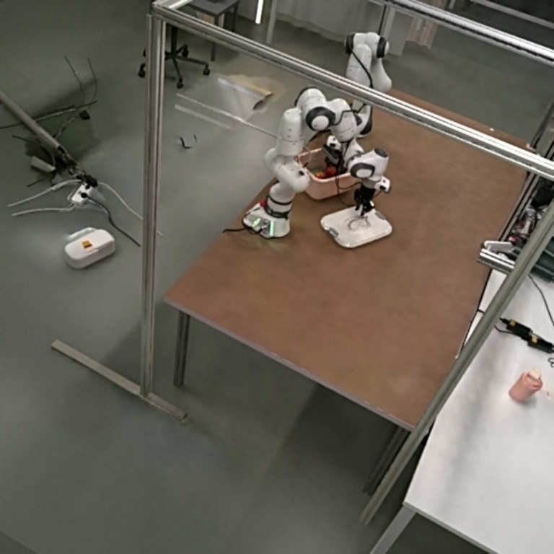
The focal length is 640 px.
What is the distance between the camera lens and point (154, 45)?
180.8 cm

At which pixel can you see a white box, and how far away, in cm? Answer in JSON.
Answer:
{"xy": [84, 253], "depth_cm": 358.9}

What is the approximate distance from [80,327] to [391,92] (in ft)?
8.026

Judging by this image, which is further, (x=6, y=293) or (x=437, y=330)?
(x=6, y=293)

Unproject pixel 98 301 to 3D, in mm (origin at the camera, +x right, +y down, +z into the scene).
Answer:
(-977, 136, 3480)

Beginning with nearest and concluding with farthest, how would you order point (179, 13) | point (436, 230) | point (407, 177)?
point (179, 13) < point (436, 230) < point (407, 177)

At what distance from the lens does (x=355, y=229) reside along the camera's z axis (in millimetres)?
3104

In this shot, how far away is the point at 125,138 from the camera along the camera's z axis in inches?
179.08

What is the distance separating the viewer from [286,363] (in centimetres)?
252.5

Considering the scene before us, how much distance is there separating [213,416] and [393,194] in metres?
1.484

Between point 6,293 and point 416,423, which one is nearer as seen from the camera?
point 416,423

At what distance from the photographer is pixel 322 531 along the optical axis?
2798mm

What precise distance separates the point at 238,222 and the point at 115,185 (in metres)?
1.479

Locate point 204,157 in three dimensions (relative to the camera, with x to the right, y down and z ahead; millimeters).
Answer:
(-517, -852, 4541)

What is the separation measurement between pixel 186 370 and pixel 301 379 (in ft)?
1.980

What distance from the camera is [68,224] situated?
3.853 metres

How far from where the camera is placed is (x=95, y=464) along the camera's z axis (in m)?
2.841

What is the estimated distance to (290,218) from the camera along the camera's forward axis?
311.2cm

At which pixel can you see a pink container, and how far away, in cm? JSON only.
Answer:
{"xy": [523, 385], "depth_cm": 248.6}
